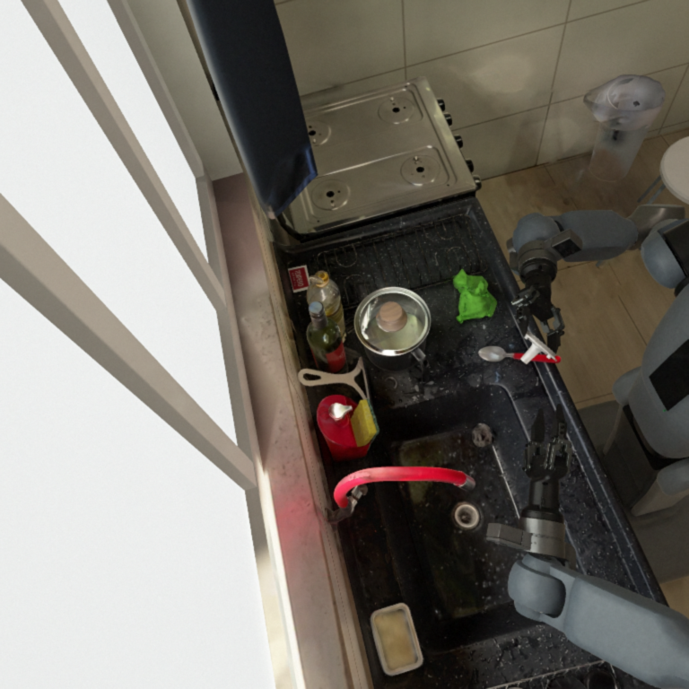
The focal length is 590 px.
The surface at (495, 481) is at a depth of one hundred thirty-eight centimetres.
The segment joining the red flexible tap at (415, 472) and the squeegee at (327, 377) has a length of forty-six centimetres.
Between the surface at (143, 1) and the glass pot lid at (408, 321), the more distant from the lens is the glass pot lid at (408, 321).
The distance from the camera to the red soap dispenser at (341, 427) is one hundred twenty-two centimetres.
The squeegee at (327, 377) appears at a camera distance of one hundred thirty-three centimetres.
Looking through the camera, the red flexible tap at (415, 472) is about ninety-one centimetres away.
